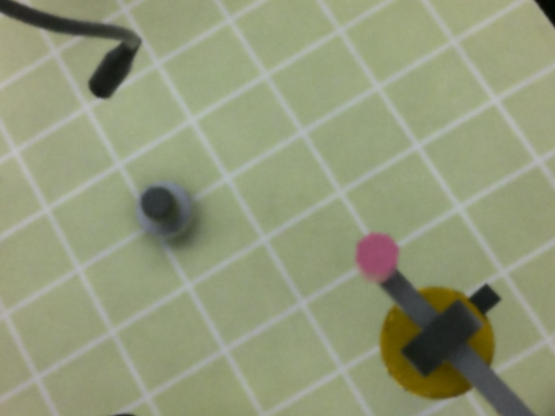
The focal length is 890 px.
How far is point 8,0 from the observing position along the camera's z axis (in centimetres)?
18.5

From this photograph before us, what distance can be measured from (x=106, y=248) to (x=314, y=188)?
0.12 m

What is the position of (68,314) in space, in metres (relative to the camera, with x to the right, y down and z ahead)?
(-0.112, 0.057, 0.475)

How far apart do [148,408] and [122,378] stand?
0.070 ft

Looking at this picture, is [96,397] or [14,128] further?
[14,128]

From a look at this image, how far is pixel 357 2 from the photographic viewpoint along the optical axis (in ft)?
1.64

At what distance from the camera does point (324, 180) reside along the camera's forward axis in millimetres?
477

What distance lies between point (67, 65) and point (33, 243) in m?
0.10

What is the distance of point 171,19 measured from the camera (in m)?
0.51

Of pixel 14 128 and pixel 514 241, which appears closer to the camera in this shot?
pixel 514 241

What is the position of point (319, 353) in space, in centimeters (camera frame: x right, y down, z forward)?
(2.1, 7.5, 45.9)

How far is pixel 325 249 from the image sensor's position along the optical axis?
0.47 metres

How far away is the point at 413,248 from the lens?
46.6 centimetres

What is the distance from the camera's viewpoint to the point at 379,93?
0.48 metres

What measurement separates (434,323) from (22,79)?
292 millimetres

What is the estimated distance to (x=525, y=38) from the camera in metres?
0.48

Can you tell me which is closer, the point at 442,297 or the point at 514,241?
the point at 442,297
